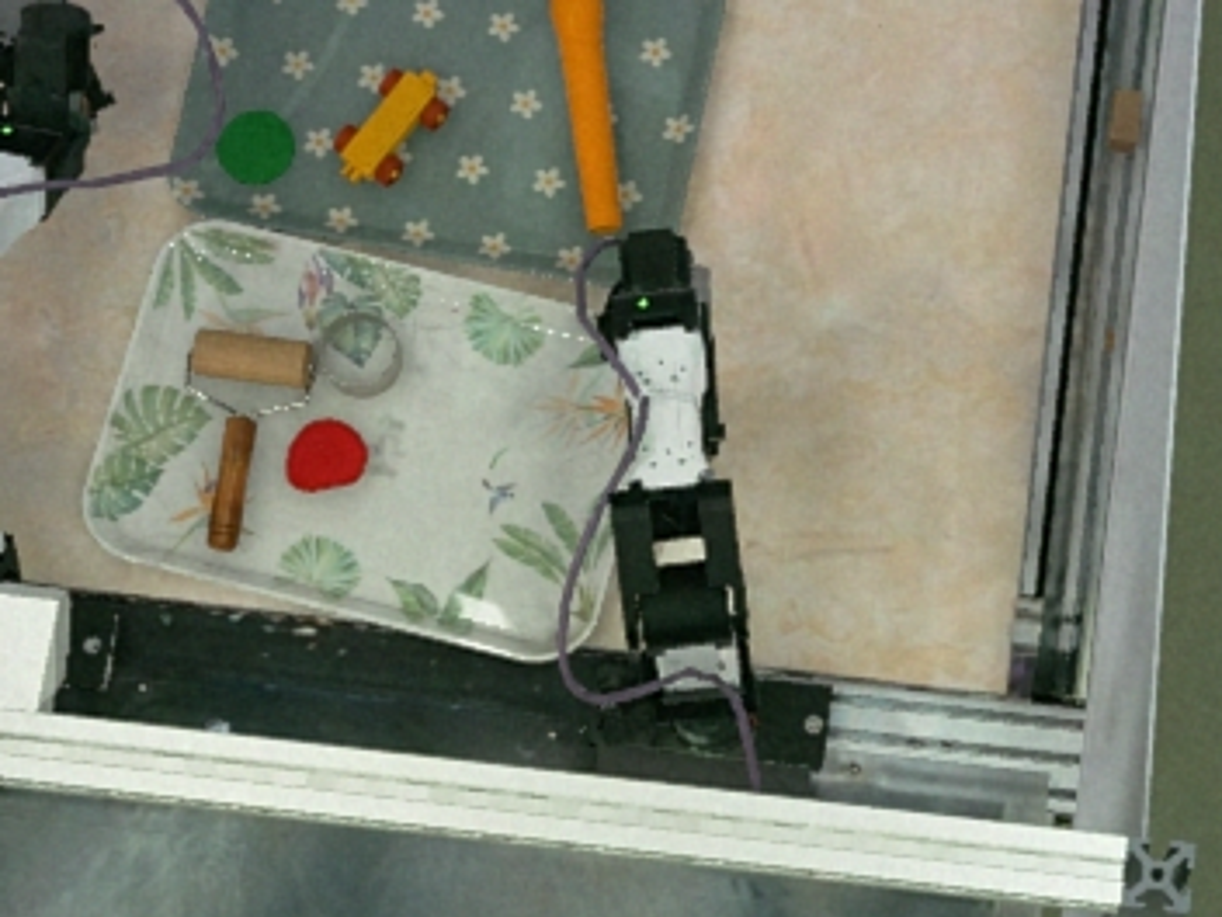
Please work out how wide the red dough seen at x=314, y=467 is. (Unit: m)
0.07
How far does the camera sit from the wooden dough roller (m)?
3.11
What is the true 3D distance from the long orange stick seen at x=602, y=185 to the flat green dough disc seen at x=251, y=154 (m)?
0.31
